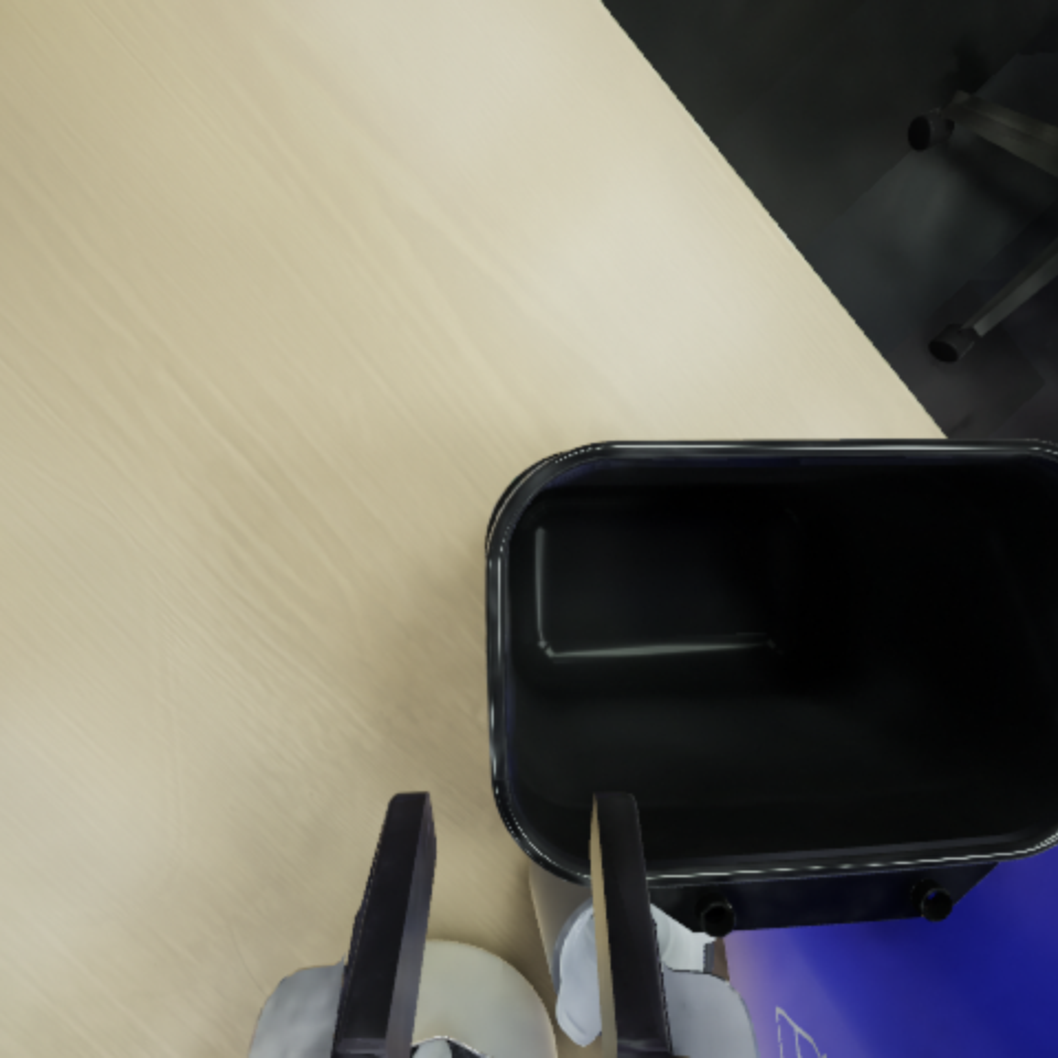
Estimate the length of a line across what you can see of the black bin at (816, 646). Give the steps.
Real size ≈ 14.2 cm
Edges: (807, 439), (807, 925)
Size in pixels = 925 - 439 = 486 px
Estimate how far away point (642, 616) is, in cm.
33.6
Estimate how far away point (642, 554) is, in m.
0.334
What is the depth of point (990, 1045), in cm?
16.9
